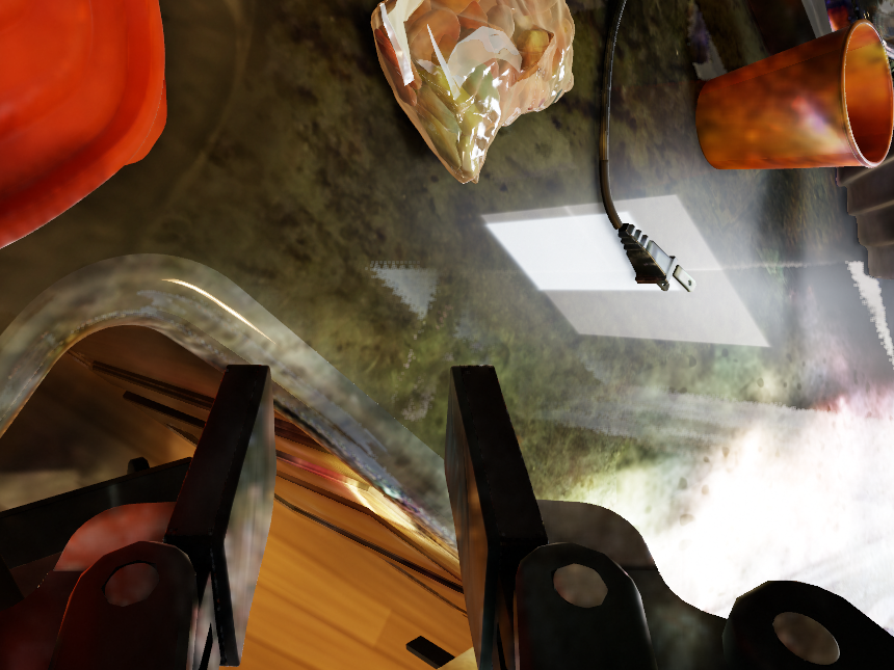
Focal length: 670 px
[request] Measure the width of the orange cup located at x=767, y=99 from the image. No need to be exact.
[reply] I'd say 7 cm.
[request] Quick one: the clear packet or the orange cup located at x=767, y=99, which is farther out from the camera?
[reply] Probably the orange cup.
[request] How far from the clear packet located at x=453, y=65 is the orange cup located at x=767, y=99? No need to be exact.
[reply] Just about 24 cm.
